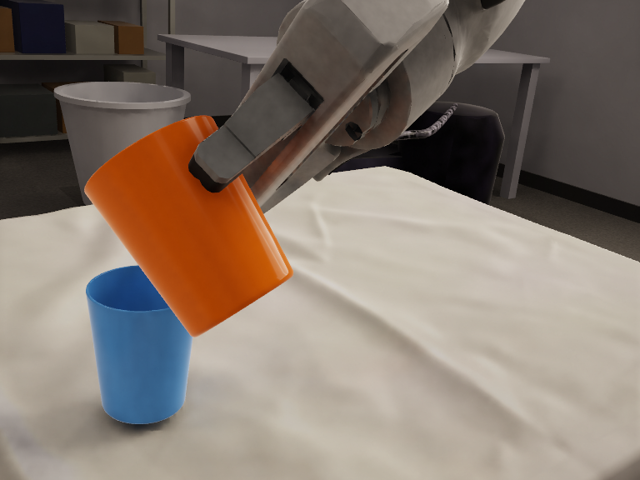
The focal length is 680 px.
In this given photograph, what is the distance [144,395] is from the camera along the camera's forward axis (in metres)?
0.390

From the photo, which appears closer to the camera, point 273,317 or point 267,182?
point 267,182

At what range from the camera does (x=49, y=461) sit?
372 mm

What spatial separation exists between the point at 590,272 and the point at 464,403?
31.6 cm

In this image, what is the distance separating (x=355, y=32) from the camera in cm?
24.4

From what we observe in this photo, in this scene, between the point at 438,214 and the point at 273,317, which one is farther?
the point at 438,214

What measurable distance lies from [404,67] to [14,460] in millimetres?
289

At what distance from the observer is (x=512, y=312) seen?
0.597 metres

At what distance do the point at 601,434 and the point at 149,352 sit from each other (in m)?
0.288

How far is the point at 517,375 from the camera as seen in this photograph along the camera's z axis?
0.499 m

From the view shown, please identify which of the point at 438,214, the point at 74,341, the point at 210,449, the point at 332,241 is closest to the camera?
the point at 210,449

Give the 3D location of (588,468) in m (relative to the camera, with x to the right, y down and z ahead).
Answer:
(0.160, 0.136, 0.404)

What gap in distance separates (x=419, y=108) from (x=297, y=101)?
0.104m

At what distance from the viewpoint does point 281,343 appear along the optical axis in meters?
0.513

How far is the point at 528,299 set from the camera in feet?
2.051

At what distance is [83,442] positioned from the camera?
15.37 inches

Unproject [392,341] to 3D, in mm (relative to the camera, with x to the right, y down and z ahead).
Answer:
(56, 79, 528)
